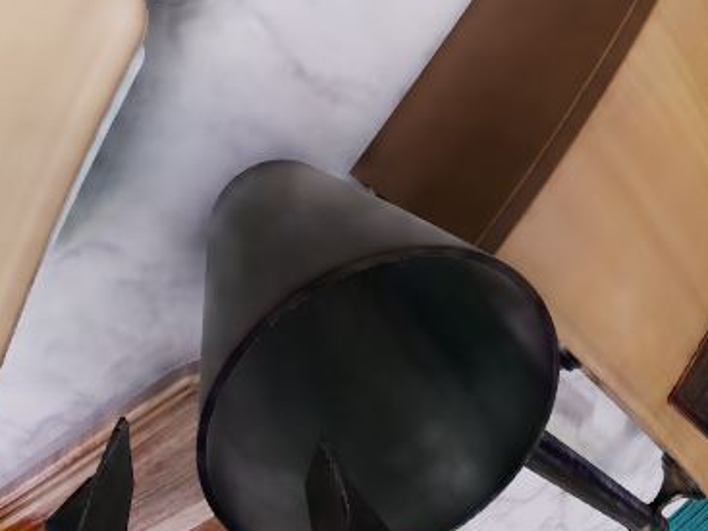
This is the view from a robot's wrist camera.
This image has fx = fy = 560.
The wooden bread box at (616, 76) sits 14.7cm from the camera.
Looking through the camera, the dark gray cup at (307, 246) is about 12.1cm away.
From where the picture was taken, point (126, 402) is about 27.0cm away.
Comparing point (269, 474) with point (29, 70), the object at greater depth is point (269, 474).
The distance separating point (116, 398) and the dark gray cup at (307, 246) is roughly 20.4cm.
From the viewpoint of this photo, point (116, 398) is 27.2cm away.
